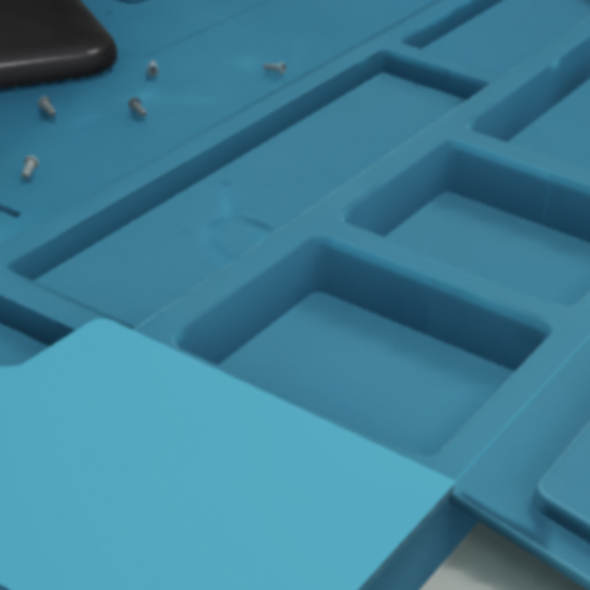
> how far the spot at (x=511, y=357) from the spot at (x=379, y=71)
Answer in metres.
0.101 m
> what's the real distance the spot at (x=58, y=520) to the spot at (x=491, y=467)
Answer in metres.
Straight line: 0.051 m.
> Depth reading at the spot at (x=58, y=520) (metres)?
Close to 0.137 m.
